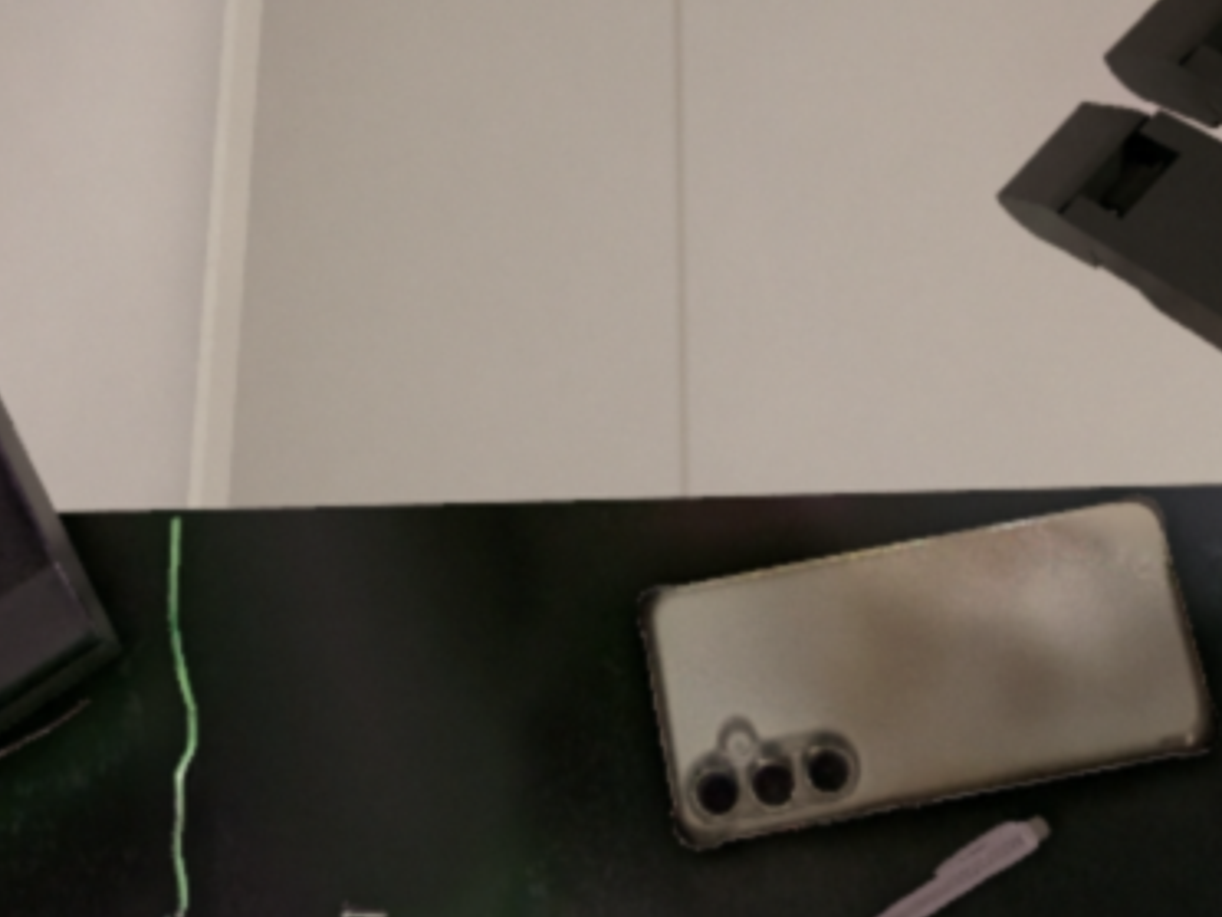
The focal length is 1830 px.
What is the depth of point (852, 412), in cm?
148.3
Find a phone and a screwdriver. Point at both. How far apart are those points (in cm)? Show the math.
Phone: pixel (737, 685), depth ≈ 58.6 cm
Screwdriver: pixel (980, 862), depth ≈ 56.6 cm
Difference across the image ≈ 9.0 cm
Depth difference = 58.6 - 56.6 = 2.0 cm
Total distance = √(difference across the image² + depth difference²) = √(9.0² + 2.0²) = 9.2 cm
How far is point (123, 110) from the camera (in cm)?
130.0
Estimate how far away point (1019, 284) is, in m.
1.509
